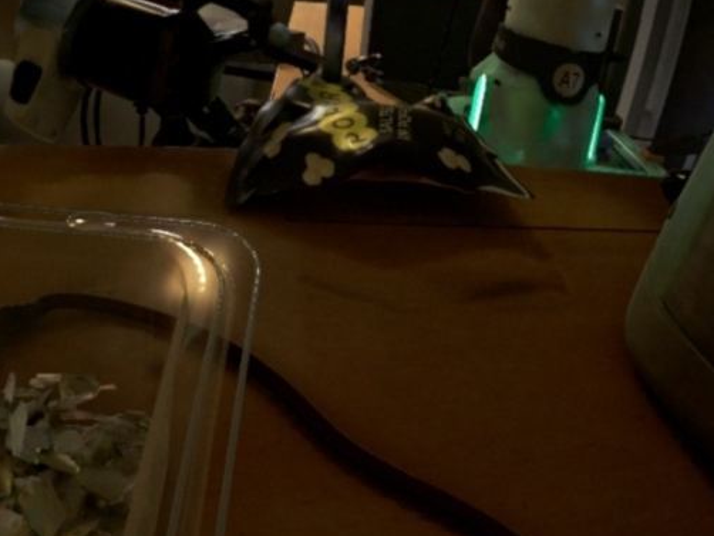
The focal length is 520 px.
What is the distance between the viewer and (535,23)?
447 millimetres

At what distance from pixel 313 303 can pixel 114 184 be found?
149mm

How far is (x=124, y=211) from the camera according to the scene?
0.866ft

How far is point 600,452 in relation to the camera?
0.597ft

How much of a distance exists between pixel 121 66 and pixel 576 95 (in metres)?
0.41

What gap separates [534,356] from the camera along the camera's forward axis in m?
0.22

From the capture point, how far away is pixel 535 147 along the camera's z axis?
0.51 m

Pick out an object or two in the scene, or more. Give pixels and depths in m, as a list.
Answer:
- black popcorn bag (288, 151): 0.276 m
- power cord (282, 391): 0.184 m

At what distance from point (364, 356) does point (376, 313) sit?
1.02 inches

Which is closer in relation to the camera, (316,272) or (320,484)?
(320,484)

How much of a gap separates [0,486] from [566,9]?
0.52 metres

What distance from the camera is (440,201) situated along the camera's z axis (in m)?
0.31

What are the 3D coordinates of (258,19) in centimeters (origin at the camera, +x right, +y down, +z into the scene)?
(-6.1, -15.7, 30.1)

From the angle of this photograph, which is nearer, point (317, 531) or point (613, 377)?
point (317, 531)

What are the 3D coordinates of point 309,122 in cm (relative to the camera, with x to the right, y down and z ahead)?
(-2.7, -8.2, 28.7)

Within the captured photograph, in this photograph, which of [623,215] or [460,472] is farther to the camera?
[623,215]

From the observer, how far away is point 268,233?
10.43 inches

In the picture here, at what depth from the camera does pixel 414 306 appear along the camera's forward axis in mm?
236
